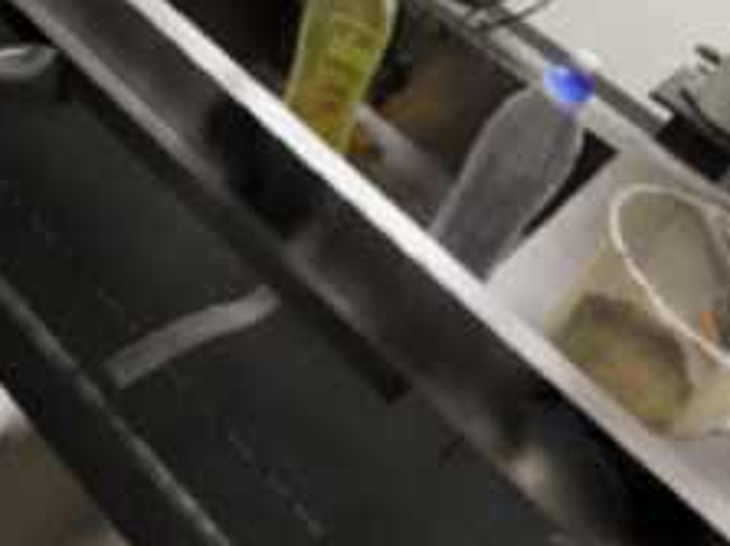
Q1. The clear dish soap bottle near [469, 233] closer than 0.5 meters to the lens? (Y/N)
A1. Y

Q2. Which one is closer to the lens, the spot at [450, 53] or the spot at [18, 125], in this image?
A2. spot at [450, 53]

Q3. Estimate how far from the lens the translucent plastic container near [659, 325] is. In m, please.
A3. 0.28

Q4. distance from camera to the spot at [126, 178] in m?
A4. 1.59

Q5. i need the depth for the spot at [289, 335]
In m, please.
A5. 1.44

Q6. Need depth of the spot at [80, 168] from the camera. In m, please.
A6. 1.56

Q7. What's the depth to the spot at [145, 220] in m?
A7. 1.52

